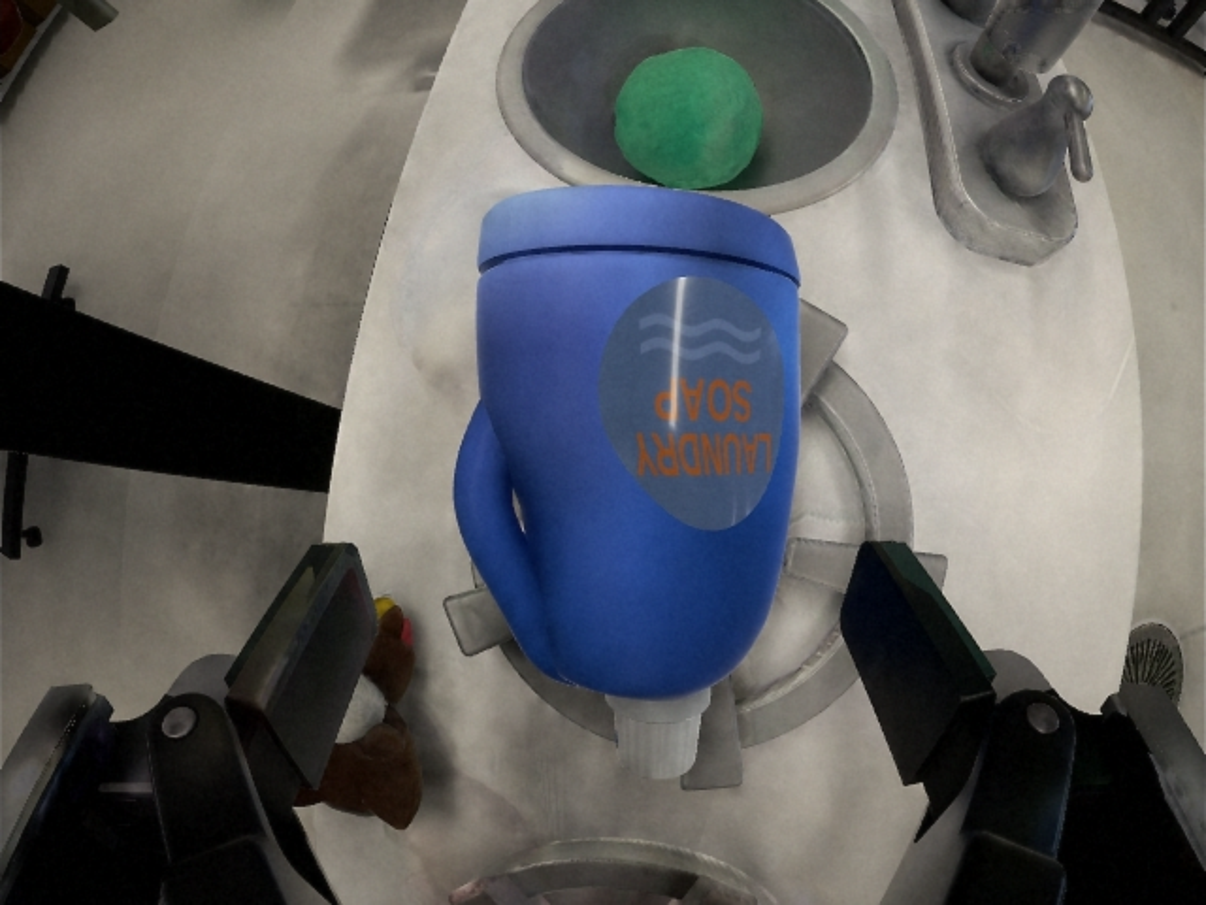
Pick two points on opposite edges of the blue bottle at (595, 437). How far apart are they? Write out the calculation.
Actual size ≈ 6.7 cm
Edge pixels: (467, 424), (798, 459)
Size in pixels = sqrt((798 - 467)^2 + (459 - 424)^2) = 333 px
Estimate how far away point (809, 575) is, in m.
0.136
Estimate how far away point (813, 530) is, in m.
0.157
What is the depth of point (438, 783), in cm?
16.5
